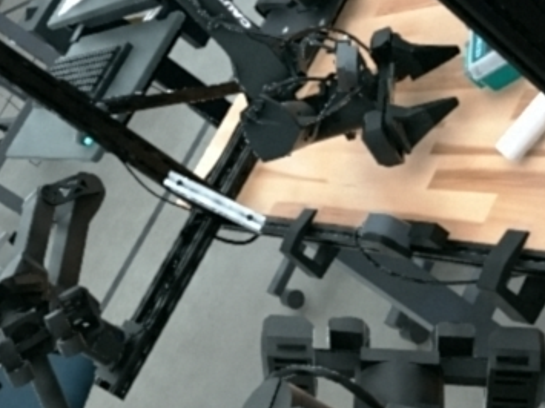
dist the surface at <77, 82> to the white bandage roll @ <515, 144> = 4 feet.
dist the surface at <62, 230> to the surface at <361, 109> = 2 feet.
dist the surface at <249, 135> to the surface at <232, 396> = 6 feet.
